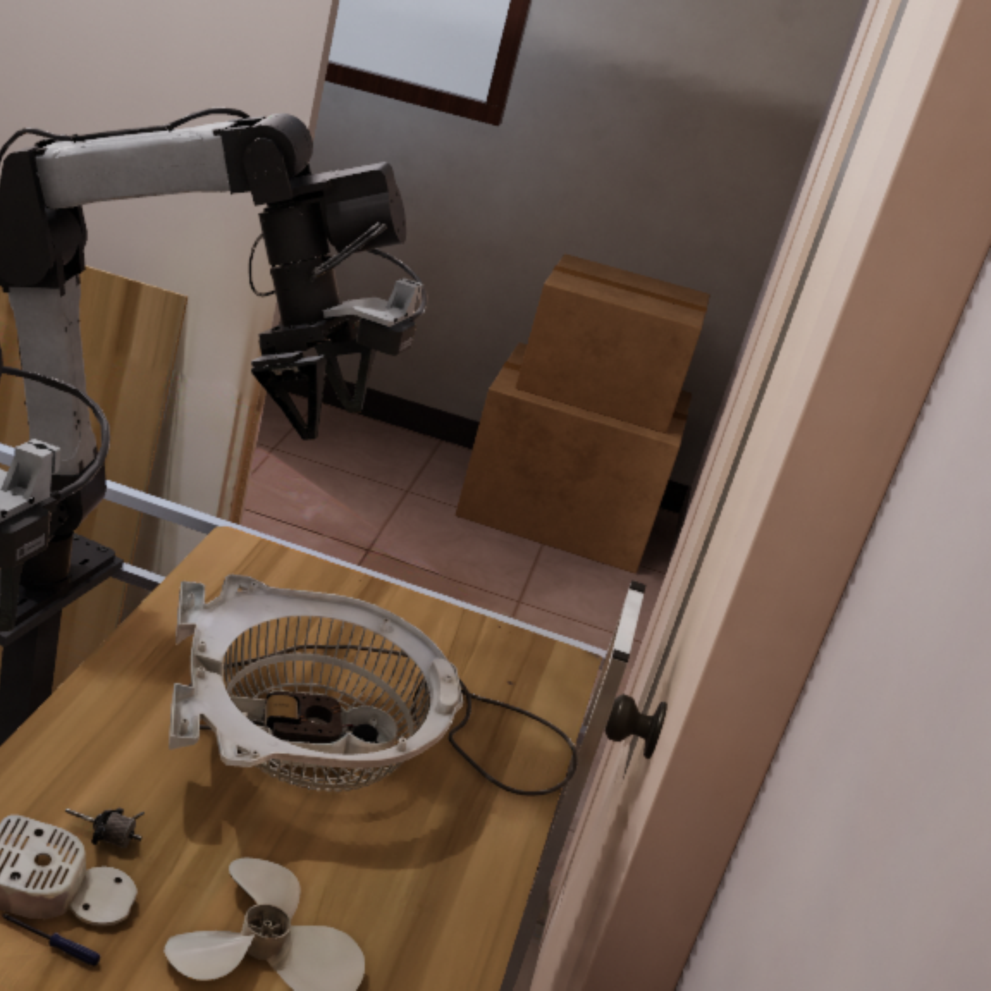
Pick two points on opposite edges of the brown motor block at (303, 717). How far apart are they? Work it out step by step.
True span: about 7.5 cm
Edges: (263, 714), (341, 720)
Apparent span = sqrt((341 - 263)^2 + (720 - 714)^2) = 78 px
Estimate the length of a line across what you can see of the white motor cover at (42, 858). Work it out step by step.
True span: about 7.4 cm
Edges: (25, 916), (53, 825)
Apparent span = sqrt((53 - 25)^2 + (916 - 825)^2) = 95 px
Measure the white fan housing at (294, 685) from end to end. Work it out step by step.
True span: about 24.6 cm
Edges: (191, 665), (453, 718)
Apparent span = sqrt((453 - 191)^2 + (718 - 665)^2) = 267 px
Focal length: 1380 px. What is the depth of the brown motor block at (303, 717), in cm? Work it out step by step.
Depth = focal length * true span / apparent span = 1380 * 7.5 / 78 = 132.7 cm
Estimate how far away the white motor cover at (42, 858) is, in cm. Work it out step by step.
Depth = focal length * true span / apparent span = 1380 * 7.4 / 95 = 107.5 cm
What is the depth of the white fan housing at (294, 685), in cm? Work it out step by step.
Depth = focal length * true span / apparent span = 1380 * 24.6 / 267 = 127.1 cm
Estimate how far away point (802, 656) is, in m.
1.159
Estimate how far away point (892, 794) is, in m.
0.788
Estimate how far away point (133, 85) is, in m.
2.161
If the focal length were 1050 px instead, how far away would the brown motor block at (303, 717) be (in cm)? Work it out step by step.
Depth = focal length * true span / apparent span = 1050 * 7.5 / 78 = 101.0 cm
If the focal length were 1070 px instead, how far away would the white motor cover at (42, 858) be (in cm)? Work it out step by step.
Depth = focal length * true span / apparent span = 1070 * 7.4 / 95 = 83.3 cm
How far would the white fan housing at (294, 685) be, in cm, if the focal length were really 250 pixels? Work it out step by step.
Depth = focal length * true span / apparent span = 250 * 24.6 / 267 = 23.0 cm
